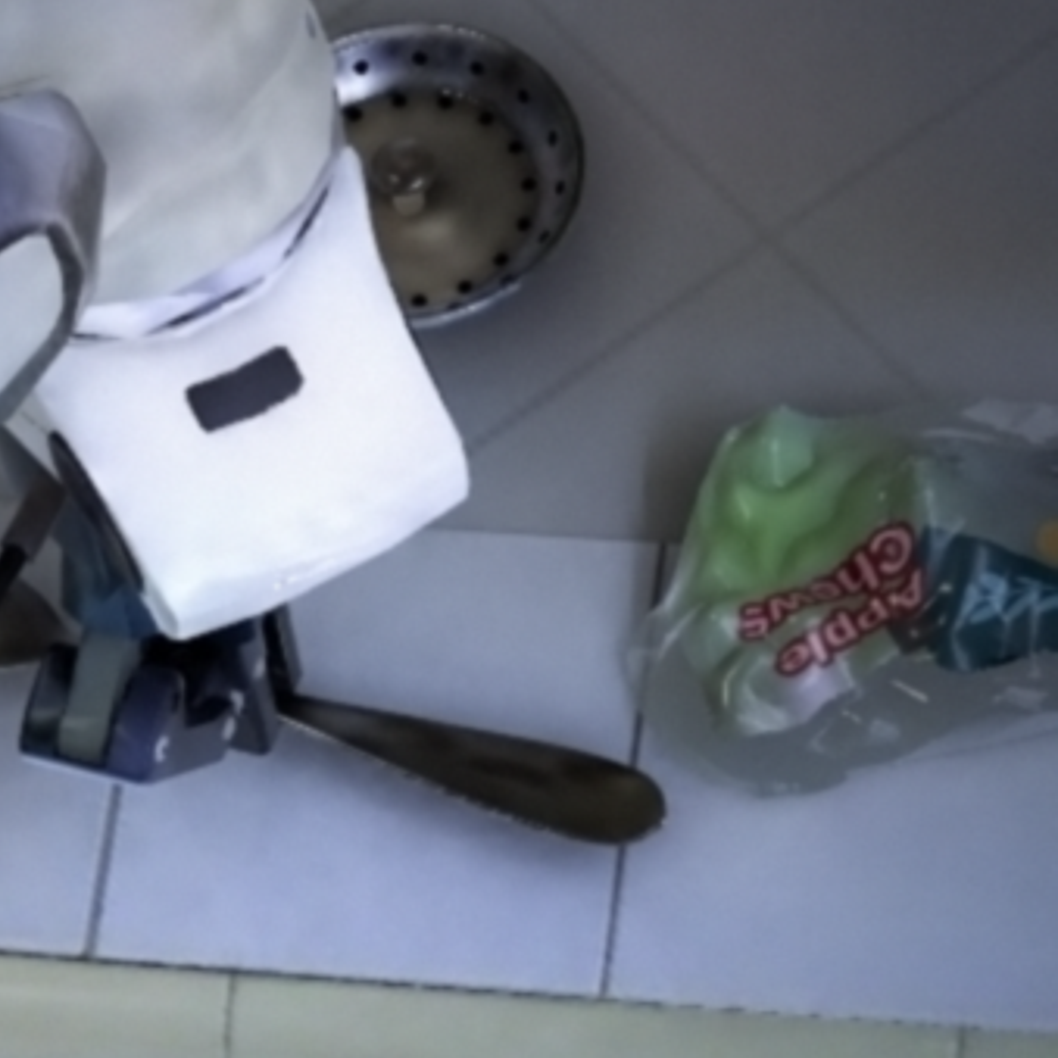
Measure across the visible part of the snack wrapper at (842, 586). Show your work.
True size ≈ 7.9 cm
Endpoints: (842, 418), (842, 782)
Apparent size = 782 − 418 = 364 px
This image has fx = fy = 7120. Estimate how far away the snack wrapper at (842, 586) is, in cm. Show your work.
Distance from the camera = focal length × true size ÷ apparent size = 7120 × 7.9 ÷ 364 = 154.5 cm
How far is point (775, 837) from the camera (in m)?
1.48
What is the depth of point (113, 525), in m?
1.28
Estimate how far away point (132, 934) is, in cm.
149.2
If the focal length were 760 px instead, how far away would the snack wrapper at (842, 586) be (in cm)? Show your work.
Distance from the camera = focal length × true size ÷ apparent size = 760 × 7.9 ÷ 364 = 16.5 cm
